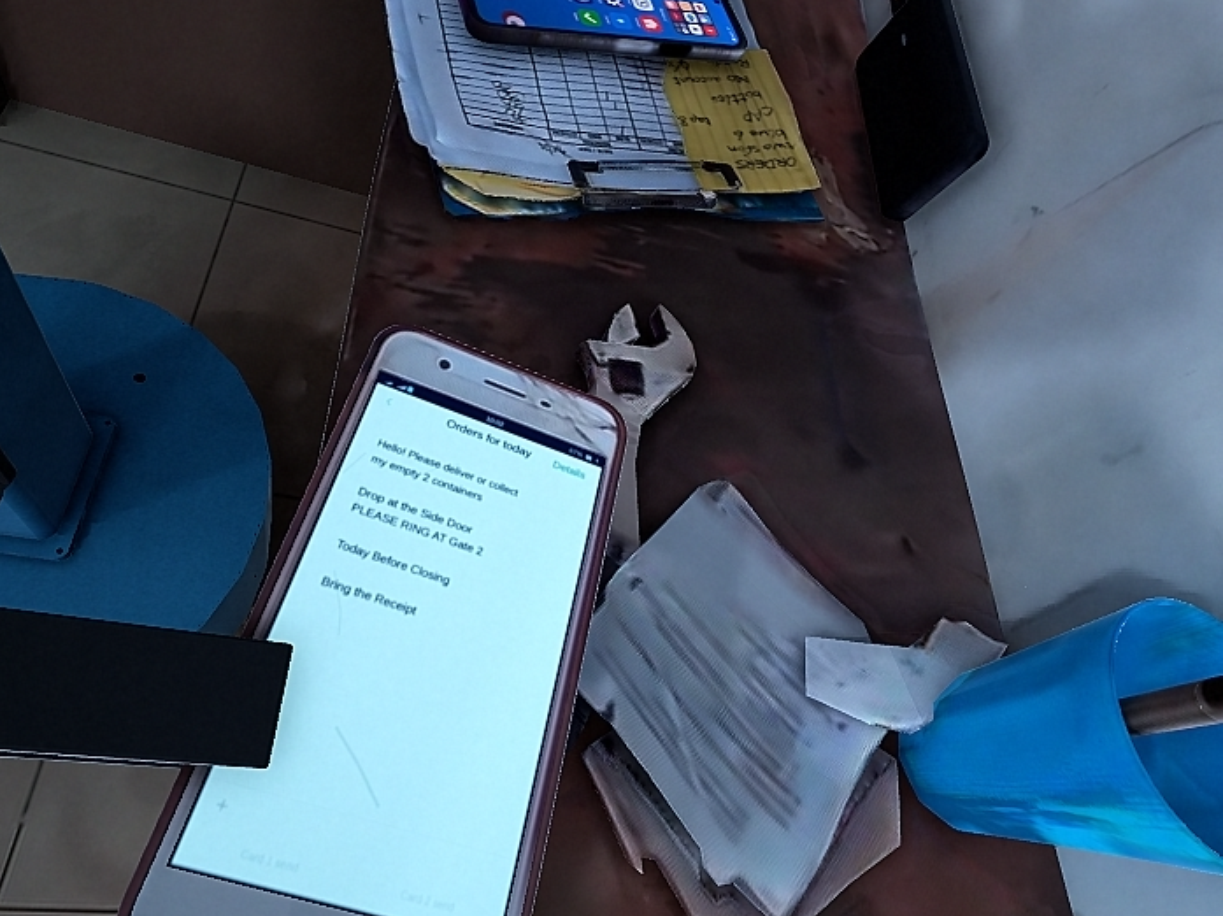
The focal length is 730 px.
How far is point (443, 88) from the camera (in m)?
0.351
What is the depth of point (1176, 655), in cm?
23.5
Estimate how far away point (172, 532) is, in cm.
86.5
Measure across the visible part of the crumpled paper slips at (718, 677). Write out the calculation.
Physical size ≈ 11.1 cm
Edges: (618, 570), (843, 810)
Size in the image = √((843 − 618)² + (810 − 570)²) = 329 px
